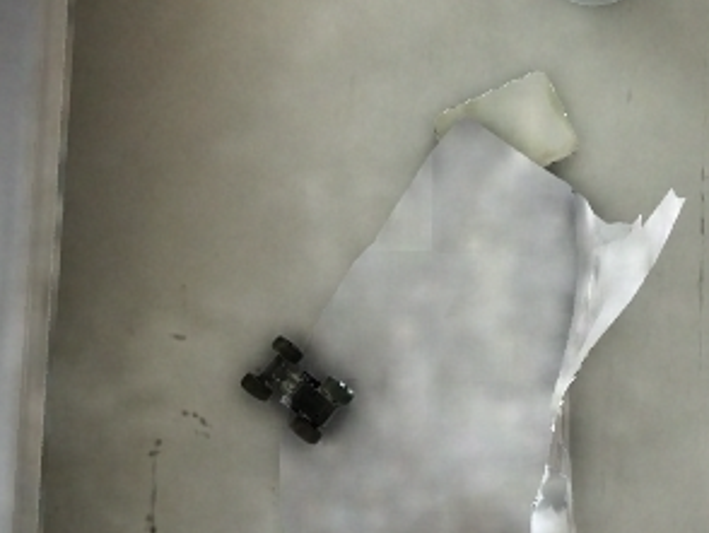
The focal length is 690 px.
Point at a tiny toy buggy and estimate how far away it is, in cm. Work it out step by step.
Pixel: (302, 401)
Edges: (267, 366), (332, 419)
Span in pixels = √((332 − 267)² + (419 − 366)²) = 84 px
Actual span ≈ 3.3 cm
Distance = focal length × actual span ÷ span in pixels = 690 × 3.3 ÷ 84 = 27.1 cm
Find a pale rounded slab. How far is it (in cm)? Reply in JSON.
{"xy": [543, 138], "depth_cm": 28.0}
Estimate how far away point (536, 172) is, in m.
0.274
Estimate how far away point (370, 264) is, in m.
0.276
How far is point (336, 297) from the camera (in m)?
0.276
